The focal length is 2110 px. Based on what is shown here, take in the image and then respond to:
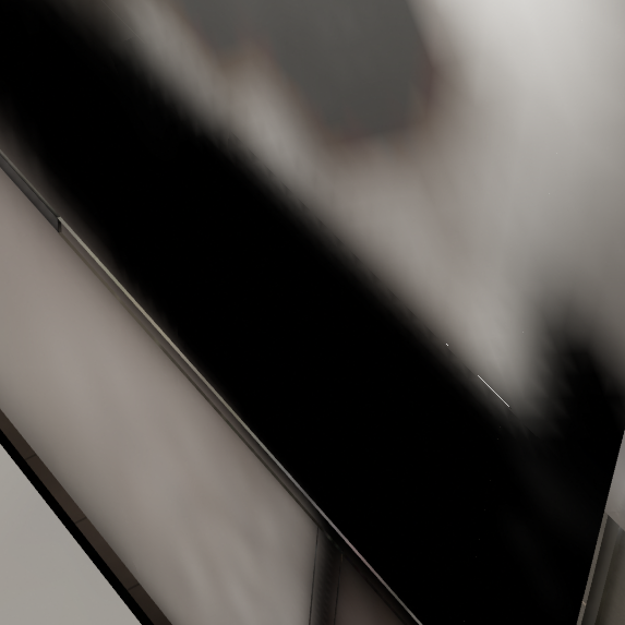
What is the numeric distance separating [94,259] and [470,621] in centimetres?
119.4

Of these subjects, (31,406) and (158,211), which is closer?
(158,211)

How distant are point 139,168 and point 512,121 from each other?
123.3 cm

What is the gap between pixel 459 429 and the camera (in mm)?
3302

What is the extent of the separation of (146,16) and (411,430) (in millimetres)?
853

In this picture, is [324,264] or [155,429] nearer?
[324,264]

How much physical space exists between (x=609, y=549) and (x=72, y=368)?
1851 mm

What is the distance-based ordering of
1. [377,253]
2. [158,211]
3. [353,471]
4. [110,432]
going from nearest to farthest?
[377,253]
[353,471]
[158,211]
[110,432]

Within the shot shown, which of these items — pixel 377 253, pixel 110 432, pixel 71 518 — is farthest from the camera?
pixel 71 518

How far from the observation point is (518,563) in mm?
3320

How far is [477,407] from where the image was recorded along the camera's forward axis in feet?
10.59

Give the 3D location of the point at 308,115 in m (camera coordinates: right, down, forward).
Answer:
(-0.007, -0.308, 3.299)

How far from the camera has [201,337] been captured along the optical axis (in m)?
4.00

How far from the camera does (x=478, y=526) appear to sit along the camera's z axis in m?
3.38

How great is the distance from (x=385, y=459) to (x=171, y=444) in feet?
2.93

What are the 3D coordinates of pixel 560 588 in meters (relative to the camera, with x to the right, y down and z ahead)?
(0.380, 0.424, 3.244)

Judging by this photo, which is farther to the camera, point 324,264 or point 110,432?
point 110,432

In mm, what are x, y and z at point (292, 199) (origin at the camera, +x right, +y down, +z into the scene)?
(-32, -186, 3457)

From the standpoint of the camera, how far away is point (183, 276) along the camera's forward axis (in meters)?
3.95

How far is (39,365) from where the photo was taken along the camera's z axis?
190.44 inches

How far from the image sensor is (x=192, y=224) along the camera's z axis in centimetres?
382.3

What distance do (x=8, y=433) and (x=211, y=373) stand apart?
4.169 feet

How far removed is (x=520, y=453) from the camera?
317.4 cm
